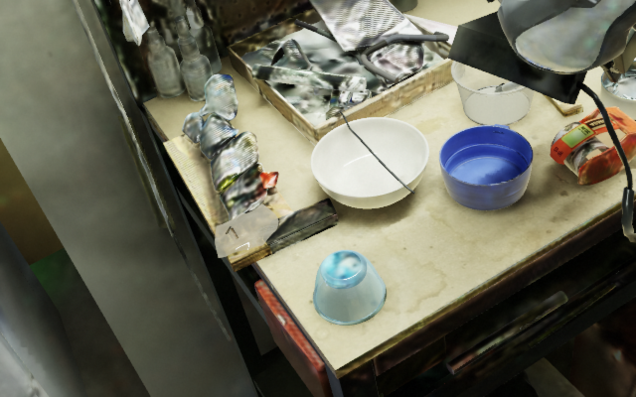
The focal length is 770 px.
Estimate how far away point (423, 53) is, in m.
1.085
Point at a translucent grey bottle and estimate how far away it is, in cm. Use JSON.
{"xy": [167, 68], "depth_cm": 113.7}
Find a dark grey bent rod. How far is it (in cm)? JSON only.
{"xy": [363, 59], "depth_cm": 106.6}
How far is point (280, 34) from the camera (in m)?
1.215
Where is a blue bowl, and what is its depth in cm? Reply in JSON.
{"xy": [492, 165], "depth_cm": 94.7}
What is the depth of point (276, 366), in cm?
167.6
